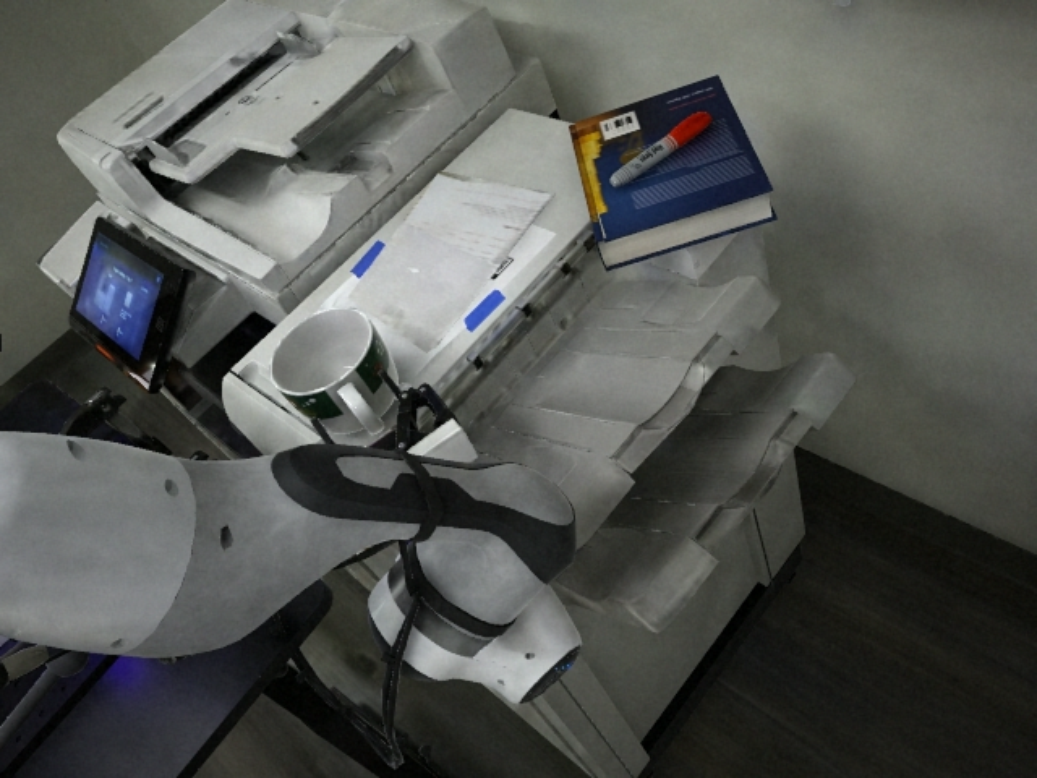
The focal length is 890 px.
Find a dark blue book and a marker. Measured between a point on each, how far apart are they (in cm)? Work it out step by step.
Dark blue book: at (695, 205), depth ~ 94.6 cm
Marker: at (634, 164), depth ~ 99.7 cm
Offset across the image ~ 8.1 cm
Depth offset = 99.7 - 94.6 = 5.1 cm
Straight-line distance = sqrt(offset across the image**2 + depth offset**2) = sqrt(8.1**2 + 5.1**2) = 9.6 cm
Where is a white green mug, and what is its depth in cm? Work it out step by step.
Pixel: (315, 359)
Edge pixels: (294, 325), (383, 414)
Span in the image = sqrt((383 - 294)**2 + (414 - 325)**2) = 126 px
Physical span ~ 13.9 cm
Distance = focal length * physical span / span in the image = 890 * 13.9 / 126 = 98.2 cm
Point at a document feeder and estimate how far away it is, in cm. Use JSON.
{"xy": [274, 175], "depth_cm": 128.3}
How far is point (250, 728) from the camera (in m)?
1.928
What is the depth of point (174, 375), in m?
1.499
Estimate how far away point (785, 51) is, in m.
1.115
